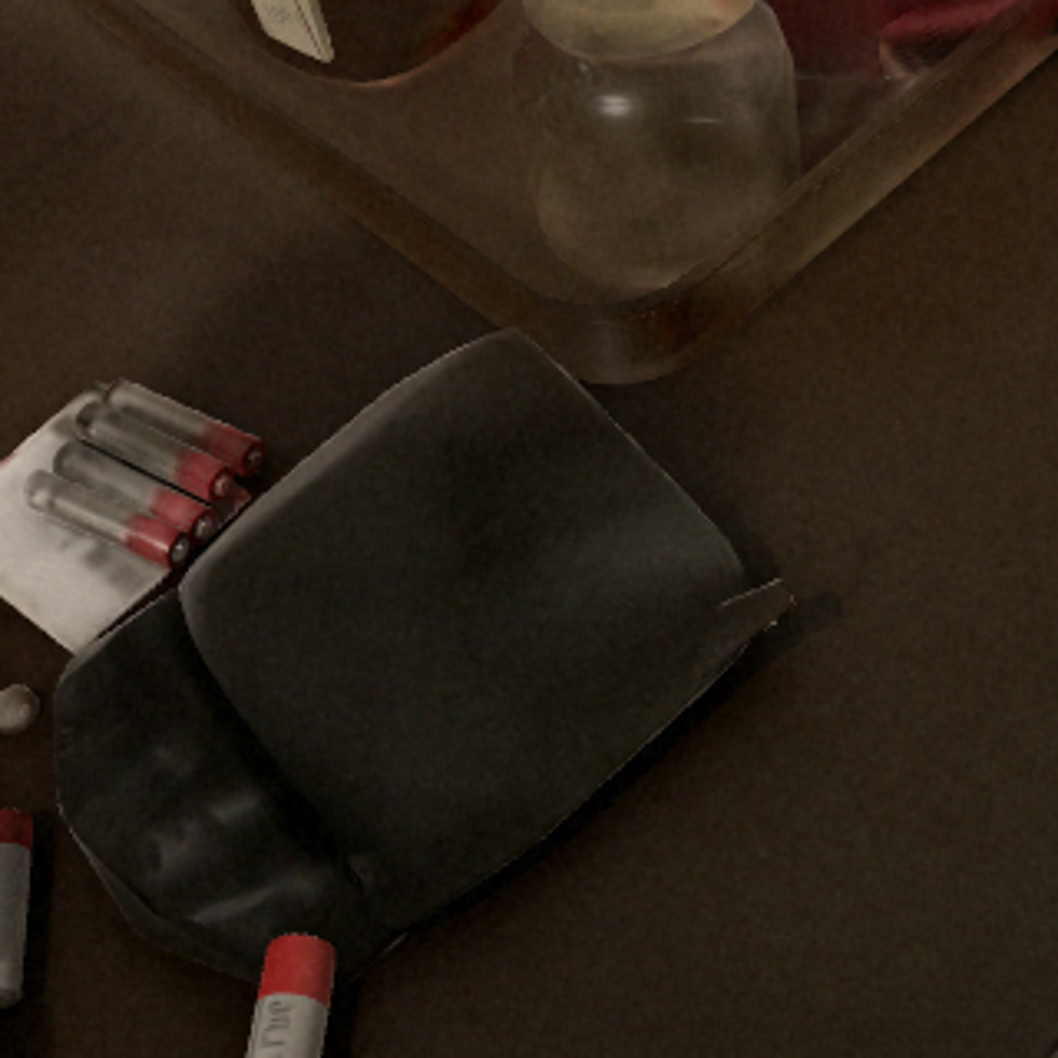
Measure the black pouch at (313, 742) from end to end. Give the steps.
Actual size ≈ 15.1 cm
Edge pixels: (121, 908), (647, 455)
Size in pixels = √((647 - 121)² + (908 - 455)²) = 694 px
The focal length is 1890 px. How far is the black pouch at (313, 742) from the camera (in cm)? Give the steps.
Distance from the camera = focal length · actual size / size in pixels = 1890 · 15.1 / 694 = 41.1 cm
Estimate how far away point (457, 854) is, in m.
0.386
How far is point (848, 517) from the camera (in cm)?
44.7
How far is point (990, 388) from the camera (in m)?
0.467
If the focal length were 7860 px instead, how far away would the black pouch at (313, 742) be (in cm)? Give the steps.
Distance from the camera = focal length · actual size / size in pixels = 7860 · 15.1 / 694 = 171.0 cm
